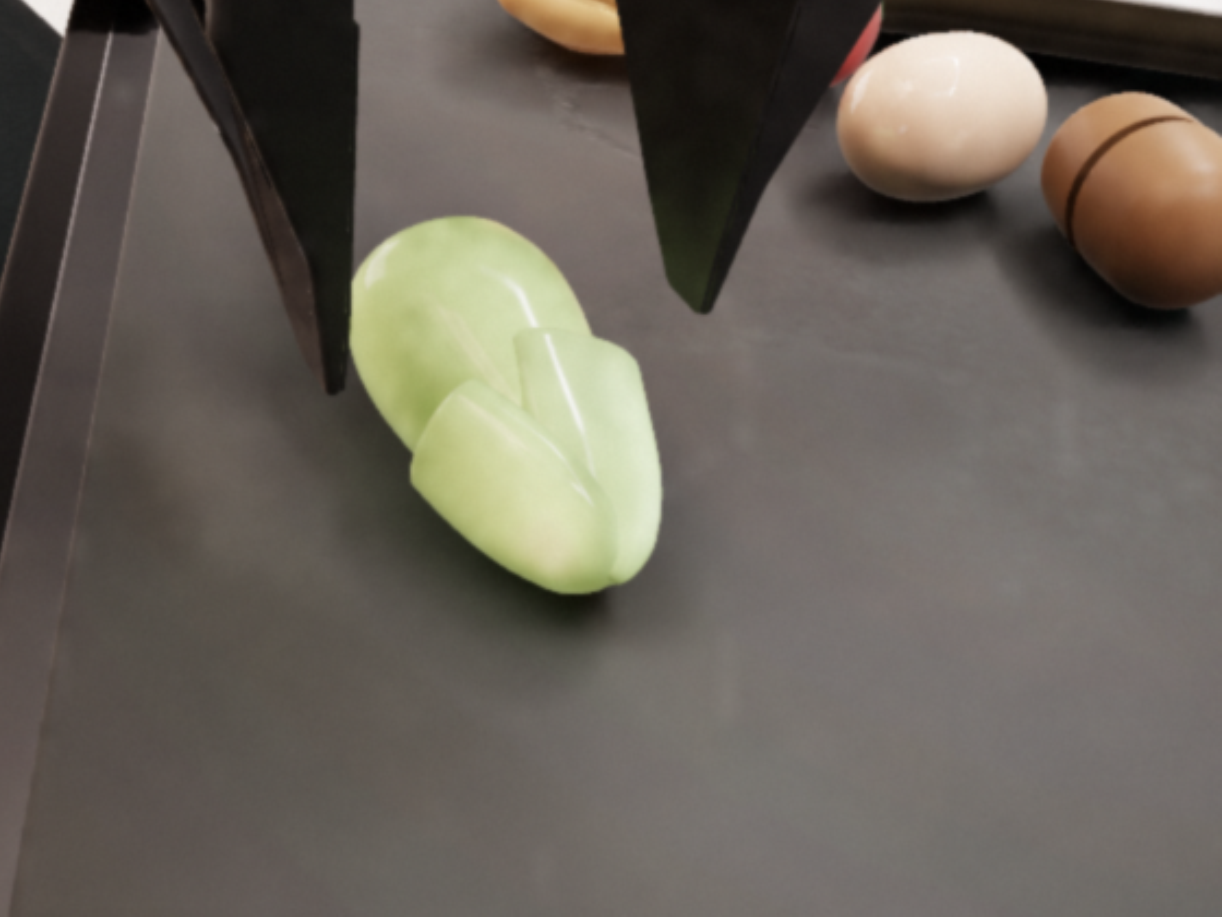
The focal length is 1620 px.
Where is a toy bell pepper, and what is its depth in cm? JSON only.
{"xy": [568, 29], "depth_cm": 45.0}
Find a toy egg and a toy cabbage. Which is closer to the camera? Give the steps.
Toy egg: pixel (967, 121), depth ≈ 40.5 cm
Toy cabbage: pixel (430, 324), depth ≈ 30.0 cm
Comparison: 30.0 < 40.5
Answer: toy cabbage
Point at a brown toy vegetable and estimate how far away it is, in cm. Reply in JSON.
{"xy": [1068, 162], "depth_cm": 40.6}
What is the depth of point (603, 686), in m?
0.288
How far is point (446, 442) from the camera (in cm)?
28.7
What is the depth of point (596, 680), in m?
0.289
